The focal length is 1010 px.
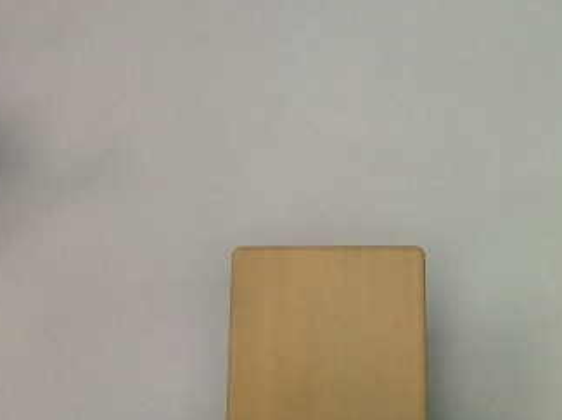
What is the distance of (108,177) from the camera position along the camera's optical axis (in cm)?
17.9

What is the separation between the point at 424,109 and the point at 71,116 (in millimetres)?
62

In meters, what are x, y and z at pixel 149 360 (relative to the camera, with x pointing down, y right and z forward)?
(0.025, -0.022, 0.169)

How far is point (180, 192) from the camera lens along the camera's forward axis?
17.7 cm

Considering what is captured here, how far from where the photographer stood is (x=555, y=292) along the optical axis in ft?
0.553

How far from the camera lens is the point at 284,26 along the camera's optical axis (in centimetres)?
18.5

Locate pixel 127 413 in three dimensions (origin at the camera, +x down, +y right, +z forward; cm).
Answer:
(3.4, -2.5, 16.7)

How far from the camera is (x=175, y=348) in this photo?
0.556 ft

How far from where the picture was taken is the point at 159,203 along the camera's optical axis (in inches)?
6.96

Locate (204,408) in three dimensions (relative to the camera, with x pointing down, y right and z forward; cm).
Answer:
(3.3, -1.3, 16.6)

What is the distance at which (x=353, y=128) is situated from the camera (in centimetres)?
17.9

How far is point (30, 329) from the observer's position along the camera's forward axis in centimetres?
17.2

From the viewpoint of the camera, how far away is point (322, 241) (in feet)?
0.569
